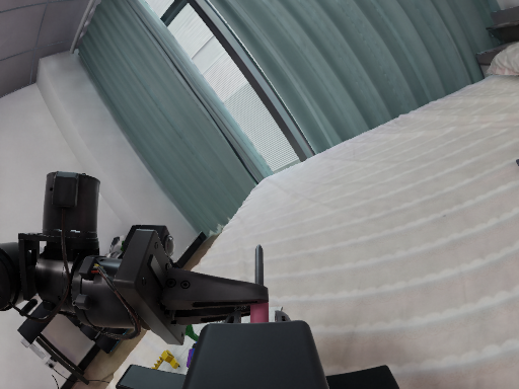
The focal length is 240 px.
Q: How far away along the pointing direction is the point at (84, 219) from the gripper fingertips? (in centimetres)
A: About 2.0 centimeters.
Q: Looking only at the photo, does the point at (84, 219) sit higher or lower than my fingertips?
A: Higher.
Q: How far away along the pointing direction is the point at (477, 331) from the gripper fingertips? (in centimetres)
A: About 1.7 centimeters.
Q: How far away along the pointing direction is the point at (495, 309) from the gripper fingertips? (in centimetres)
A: About 2.1 centimeters.
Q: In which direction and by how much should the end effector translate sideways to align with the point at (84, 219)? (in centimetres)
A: Left by 14.6 centimeters.
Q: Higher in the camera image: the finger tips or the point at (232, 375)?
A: The finger tips.
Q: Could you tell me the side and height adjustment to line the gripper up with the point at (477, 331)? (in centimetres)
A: Right by 29.2 centimeters; down by 10.1 centimeters.
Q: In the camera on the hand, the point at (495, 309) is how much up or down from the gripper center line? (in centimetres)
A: Down by 7.7 centimeters.
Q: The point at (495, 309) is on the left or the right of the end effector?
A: Right.
